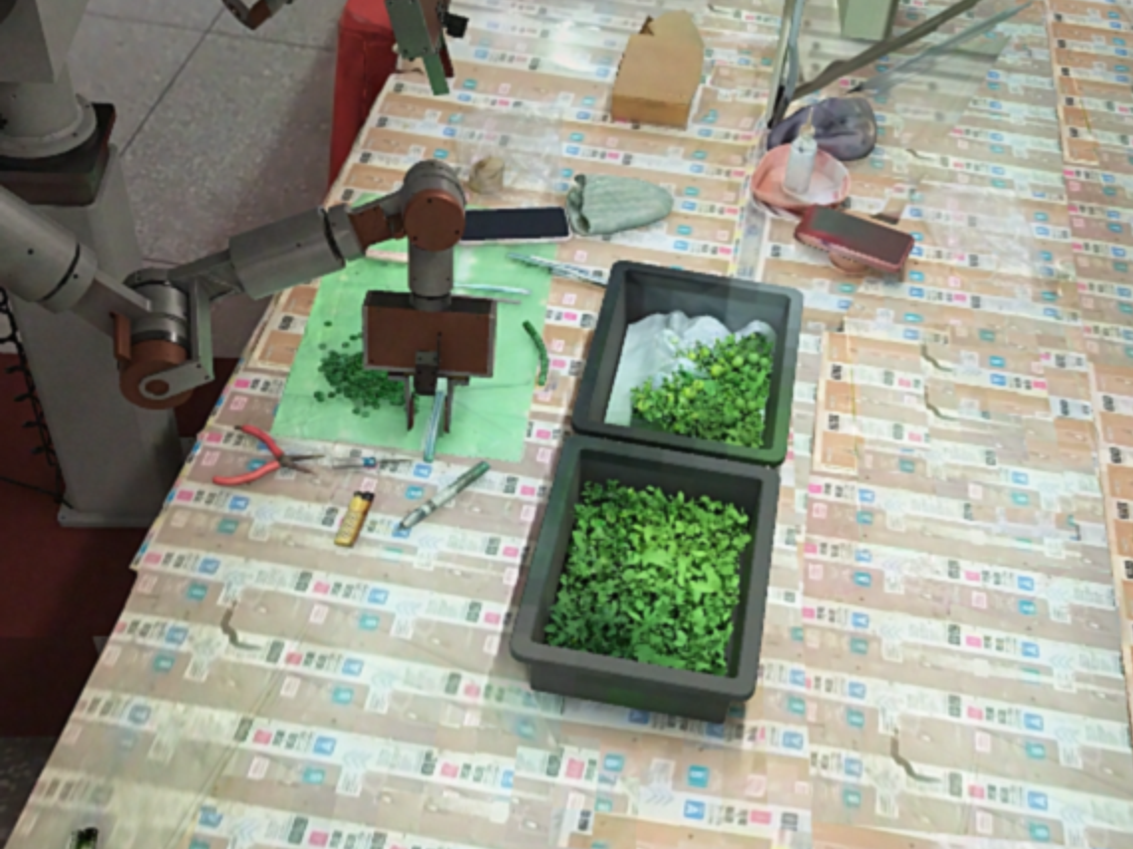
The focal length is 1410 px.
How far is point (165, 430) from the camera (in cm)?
208.2
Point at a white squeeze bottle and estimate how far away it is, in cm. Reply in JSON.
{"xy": [800, 185], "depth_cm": 211.4}
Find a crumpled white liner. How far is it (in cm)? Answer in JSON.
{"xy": [641, 339], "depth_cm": 185.6}
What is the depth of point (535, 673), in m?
1.453
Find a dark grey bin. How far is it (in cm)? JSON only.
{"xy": [738, 307], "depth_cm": 184.2}
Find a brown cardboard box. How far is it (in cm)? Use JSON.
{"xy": [662, 54], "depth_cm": 220.5}
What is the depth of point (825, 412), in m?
1.812
